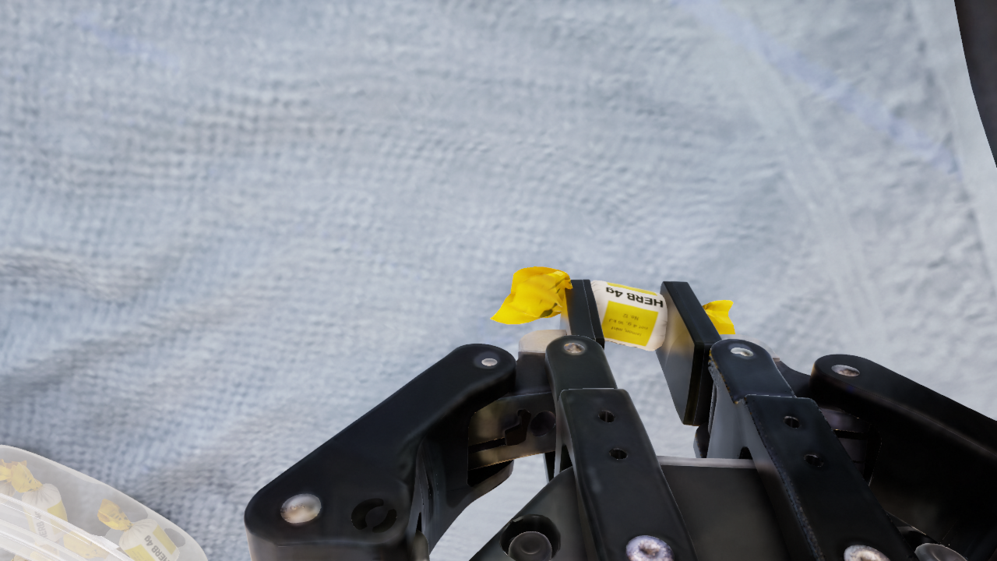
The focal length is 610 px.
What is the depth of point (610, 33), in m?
0.195
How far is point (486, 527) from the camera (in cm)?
27.1
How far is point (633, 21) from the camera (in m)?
0.194
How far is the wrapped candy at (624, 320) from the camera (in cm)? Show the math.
Actual size ~ 1.6 cm
Endpoints: (620, 344), (632, 287)
Size in pixels = sqrt((632 - 620)**2 + (344 - 287)**2) = 58 px
Distance from the camera = focal length * actual size / size in pixels = 610 * 1.6 / 58 = 16.8 cm
